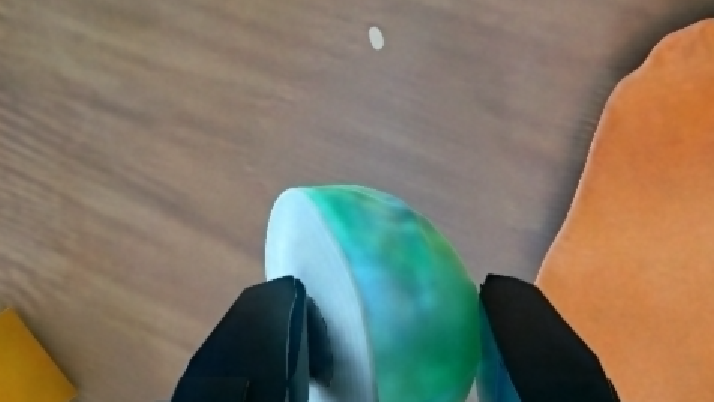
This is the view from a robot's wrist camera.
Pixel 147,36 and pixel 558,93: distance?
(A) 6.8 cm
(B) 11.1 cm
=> (B) 11.1 cm
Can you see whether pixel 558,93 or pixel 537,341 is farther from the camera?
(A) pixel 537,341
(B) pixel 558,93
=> (B) pixel 558,93
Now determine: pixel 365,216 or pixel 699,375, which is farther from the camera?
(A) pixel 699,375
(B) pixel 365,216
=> (A) pixel 699,375
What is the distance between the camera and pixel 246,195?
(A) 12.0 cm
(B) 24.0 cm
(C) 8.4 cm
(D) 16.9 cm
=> (B) 24.0 cm
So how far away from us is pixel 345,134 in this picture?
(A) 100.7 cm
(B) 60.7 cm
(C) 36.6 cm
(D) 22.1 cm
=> (D) 22.1 cm
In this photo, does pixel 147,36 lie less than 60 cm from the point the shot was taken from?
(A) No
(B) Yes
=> (B) Yes
